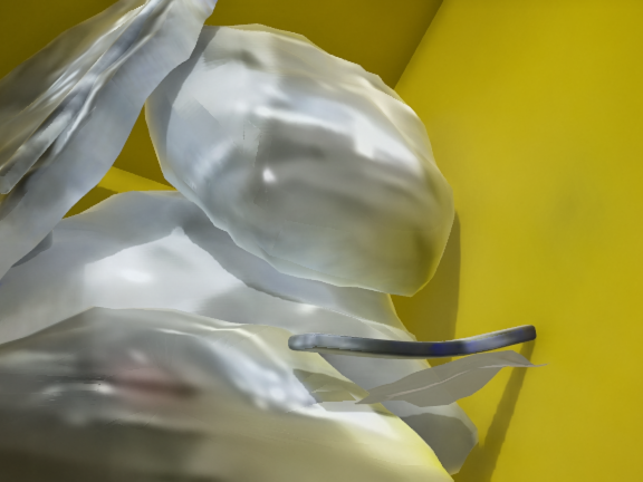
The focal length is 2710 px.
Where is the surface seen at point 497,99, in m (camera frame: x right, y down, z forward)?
(0.037, -0.029, 0.566)

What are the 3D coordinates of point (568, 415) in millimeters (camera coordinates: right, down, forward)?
(44, 31, 486)

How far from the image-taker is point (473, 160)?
0.565 meters

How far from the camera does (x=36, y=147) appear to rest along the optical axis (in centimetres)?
51.1

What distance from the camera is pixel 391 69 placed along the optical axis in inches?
24.30

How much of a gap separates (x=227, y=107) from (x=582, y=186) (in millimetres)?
72

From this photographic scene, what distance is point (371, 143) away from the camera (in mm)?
536

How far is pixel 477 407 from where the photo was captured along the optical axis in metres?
0.520

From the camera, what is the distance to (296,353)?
1.609ft

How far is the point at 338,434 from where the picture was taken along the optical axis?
47.5 cm

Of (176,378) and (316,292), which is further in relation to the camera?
(316,292)

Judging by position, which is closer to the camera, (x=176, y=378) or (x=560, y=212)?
(x=176, y=378)

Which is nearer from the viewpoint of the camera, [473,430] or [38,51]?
[473,430]

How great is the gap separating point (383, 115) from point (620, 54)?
0.176ft

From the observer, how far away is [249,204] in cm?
51.6

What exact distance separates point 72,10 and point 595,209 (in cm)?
14.5

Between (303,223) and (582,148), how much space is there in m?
0.056
